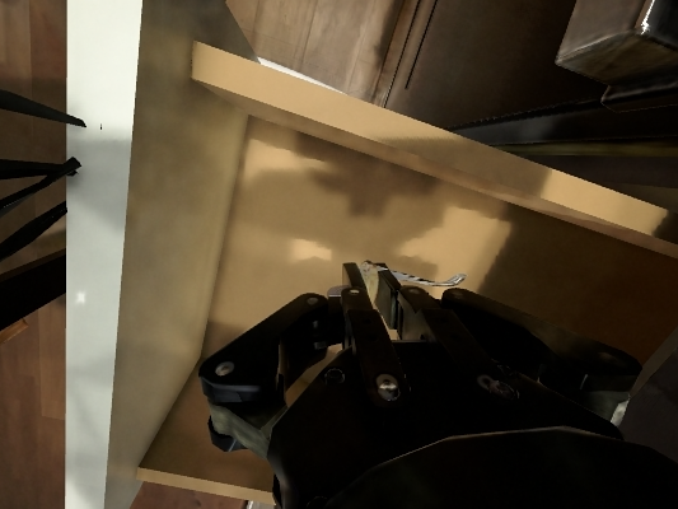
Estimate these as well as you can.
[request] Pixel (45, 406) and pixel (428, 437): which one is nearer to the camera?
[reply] pixel (428, 437)
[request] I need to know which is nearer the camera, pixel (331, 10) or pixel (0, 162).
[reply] pixel (0, 162)
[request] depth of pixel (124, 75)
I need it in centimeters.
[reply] 7.2
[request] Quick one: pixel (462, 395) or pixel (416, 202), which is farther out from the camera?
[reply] pixel (416, 202)
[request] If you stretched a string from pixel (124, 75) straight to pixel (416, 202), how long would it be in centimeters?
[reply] 19.9
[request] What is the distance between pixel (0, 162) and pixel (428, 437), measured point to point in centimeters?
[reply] 12.5
